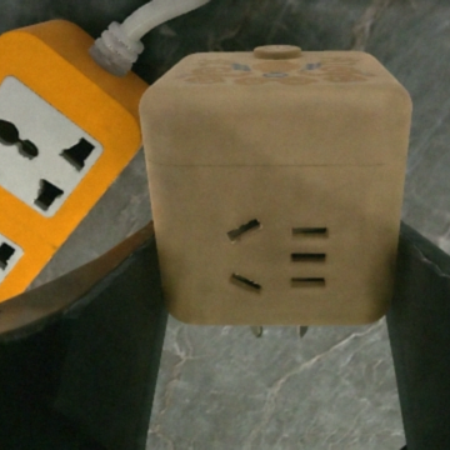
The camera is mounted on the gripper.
The tan cube socket adapter and the white cable differ in depth, and the closer of them is the tan cube socket adapter.
Width-wise, the tan cube socket adapter comes in at 0.054 meters.
